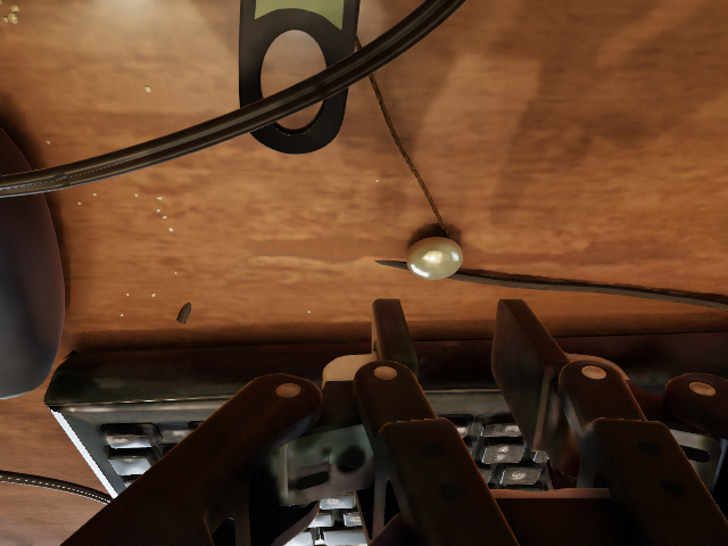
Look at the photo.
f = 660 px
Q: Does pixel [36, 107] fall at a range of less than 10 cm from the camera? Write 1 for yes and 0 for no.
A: 0
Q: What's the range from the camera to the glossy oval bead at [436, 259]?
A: ~19 cm
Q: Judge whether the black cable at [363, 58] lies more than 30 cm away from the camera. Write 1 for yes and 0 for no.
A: 0
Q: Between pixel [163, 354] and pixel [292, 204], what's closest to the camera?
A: pixel [292, 204]
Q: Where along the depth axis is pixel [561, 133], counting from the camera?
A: ~18 cm
